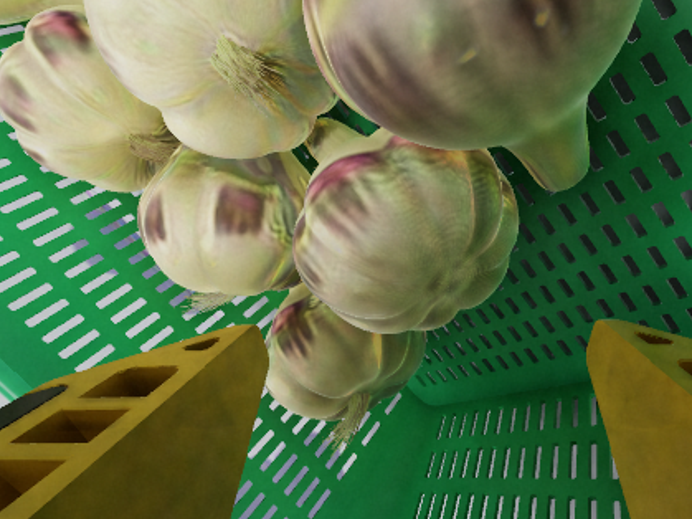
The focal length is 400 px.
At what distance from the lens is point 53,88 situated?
0.442 feet

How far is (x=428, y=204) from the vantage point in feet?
0.281

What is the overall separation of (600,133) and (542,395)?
0.356ft

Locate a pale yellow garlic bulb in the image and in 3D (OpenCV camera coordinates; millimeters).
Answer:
(456, 235), at (26, -6, 87)

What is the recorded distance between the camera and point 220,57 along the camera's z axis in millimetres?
94

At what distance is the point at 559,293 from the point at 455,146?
0.281ft

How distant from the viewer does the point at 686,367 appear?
0.063m

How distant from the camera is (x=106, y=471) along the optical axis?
0.201 feet

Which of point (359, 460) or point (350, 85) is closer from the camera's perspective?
point (350, 85)

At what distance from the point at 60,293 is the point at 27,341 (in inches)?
0.70

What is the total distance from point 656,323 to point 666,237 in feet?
0.104

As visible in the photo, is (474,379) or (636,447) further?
(474,379)

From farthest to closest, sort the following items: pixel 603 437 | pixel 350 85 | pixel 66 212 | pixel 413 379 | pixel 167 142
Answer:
pixel 413 379 → pixel 66 212 → pixel 167 142 → pixel 603 437 → pixel 350 85

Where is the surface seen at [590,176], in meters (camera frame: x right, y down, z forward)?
(0.071, -0.024, 0.102)

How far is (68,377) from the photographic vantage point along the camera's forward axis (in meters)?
0.084

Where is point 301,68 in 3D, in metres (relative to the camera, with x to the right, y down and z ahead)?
(-0.009, -0.047, 0.101)

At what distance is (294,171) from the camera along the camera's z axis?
0.144m

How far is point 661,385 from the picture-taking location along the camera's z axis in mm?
61
